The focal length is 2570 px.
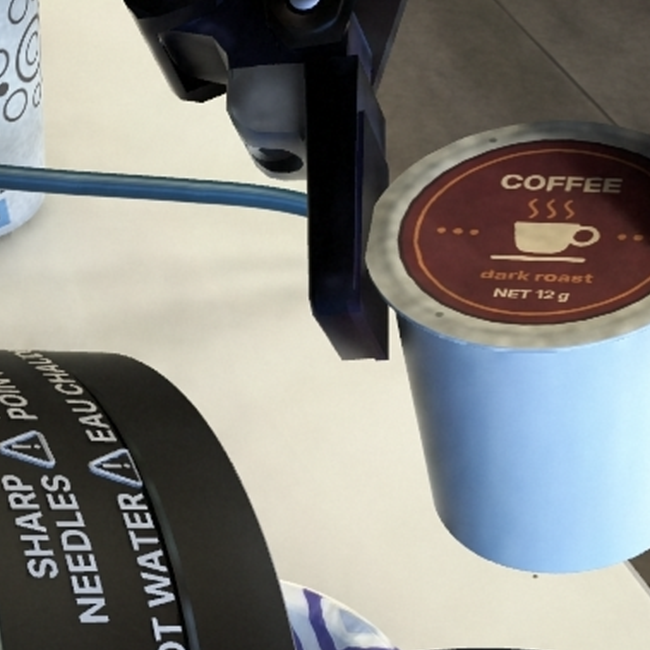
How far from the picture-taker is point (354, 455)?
2.782 feet

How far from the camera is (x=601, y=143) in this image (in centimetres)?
35.5

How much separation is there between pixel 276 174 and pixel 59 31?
71.0 centimetres

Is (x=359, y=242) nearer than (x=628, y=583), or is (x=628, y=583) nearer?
(x=359, y=242)

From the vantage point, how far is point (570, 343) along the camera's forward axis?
0.322m

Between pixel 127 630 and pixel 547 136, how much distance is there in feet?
0.459

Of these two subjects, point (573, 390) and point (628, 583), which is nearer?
point (573, 390)

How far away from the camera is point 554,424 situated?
0.335 meters

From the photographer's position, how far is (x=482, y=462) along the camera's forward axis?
34.4 centimetres

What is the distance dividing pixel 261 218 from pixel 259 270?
1.20 inches

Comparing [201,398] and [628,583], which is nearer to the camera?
[628,583]

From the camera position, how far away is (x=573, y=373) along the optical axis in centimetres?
32.9

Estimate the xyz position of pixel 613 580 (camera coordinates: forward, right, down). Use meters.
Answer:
(0.796, 0.090, 0.079)

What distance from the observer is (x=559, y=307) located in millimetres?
328

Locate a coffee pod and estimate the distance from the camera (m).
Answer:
(606, 350), 0.327 m

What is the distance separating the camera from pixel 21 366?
0.879 ft

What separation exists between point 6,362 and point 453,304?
8.0 centimetres

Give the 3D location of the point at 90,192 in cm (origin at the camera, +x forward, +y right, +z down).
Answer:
(88.0, -8.0, -4.5)
